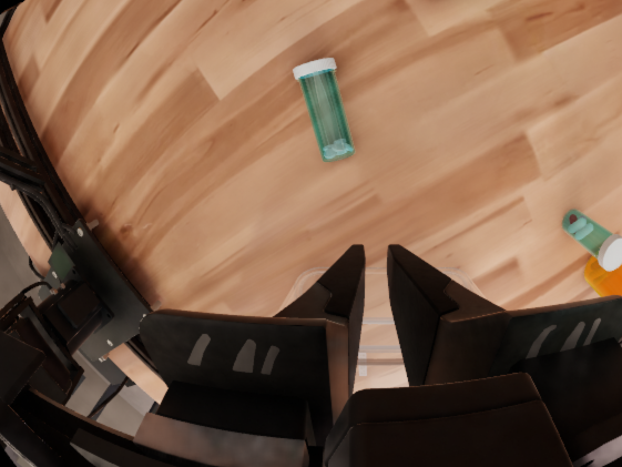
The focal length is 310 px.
Input: If I want the jaws centered on the teal medicine bottle near [333, 144] vertically in the wrist view, how far up or down do I go (meters)?
Output: up by 0.027
Input: Robot hand: nearer to the point at [365, 110] or to the point at [532, 18]?
Output: point at [365, 110]
Input: Let me know the depth of the teal medicine bottle near [333, 144]. [meters] Leave out the unit.
Output: 0.181
Input: left or right of the jaws: the teal medicine bottle near [333, 144]
Output: left
